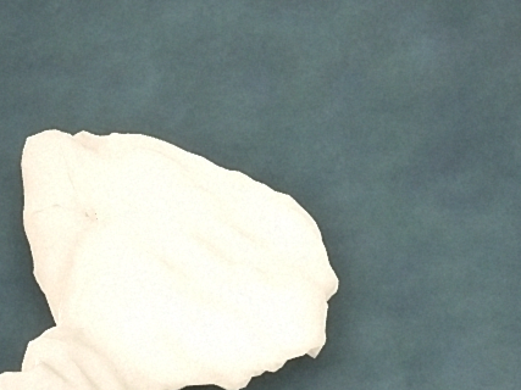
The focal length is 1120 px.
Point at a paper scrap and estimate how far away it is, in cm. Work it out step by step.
Pixel: (137, 322)
Edges: (53, 316), (319, 350)
Apparent size = √((319 - 53)² + (350 - 316)²) = 268 px
Actual size ≈ 5.5 cm
Depth = focal length · actual size / apparent size = 1120 · 5.5 / 268 = 23.0 cm
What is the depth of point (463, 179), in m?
0.28
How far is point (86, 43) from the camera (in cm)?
28.9
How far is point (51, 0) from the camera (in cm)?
29.4
